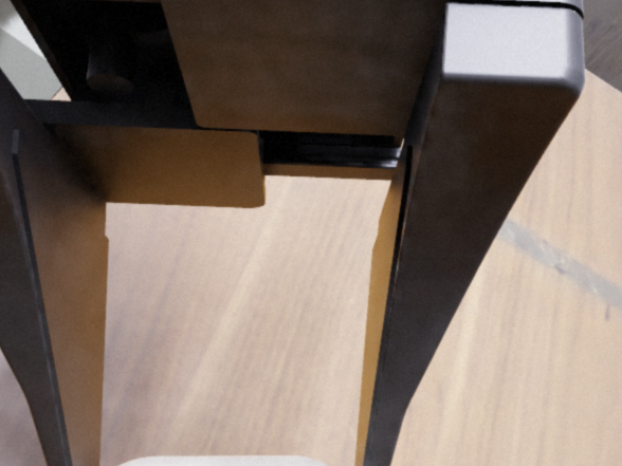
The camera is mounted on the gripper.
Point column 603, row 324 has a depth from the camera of 0.45 m.
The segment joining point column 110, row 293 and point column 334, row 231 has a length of 0.12 m.
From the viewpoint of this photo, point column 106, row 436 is 0.29 m away.
